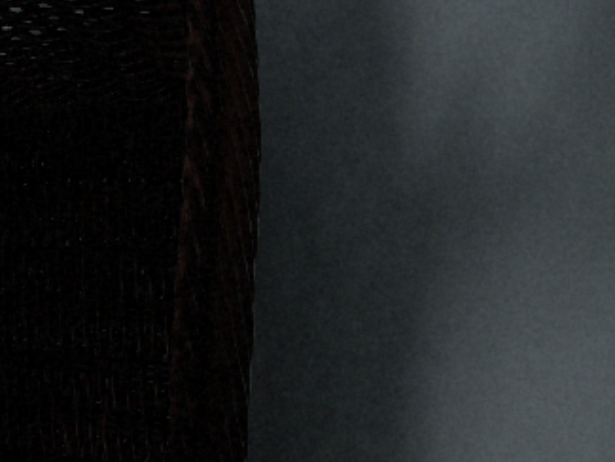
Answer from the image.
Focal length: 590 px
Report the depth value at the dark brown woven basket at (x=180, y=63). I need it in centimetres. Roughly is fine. roughly 20 cm
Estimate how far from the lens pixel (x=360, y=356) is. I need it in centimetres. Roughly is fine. roughly 21 cm
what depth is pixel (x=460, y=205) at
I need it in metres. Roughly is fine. roughly 0.21 m
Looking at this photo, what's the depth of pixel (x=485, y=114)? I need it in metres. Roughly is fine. roughly 0.21 m
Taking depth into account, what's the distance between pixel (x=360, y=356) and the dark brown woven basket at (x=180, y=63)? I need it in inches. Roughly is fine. roughly 5 in
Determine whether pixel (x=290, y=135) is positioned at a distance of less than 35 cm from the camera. yes
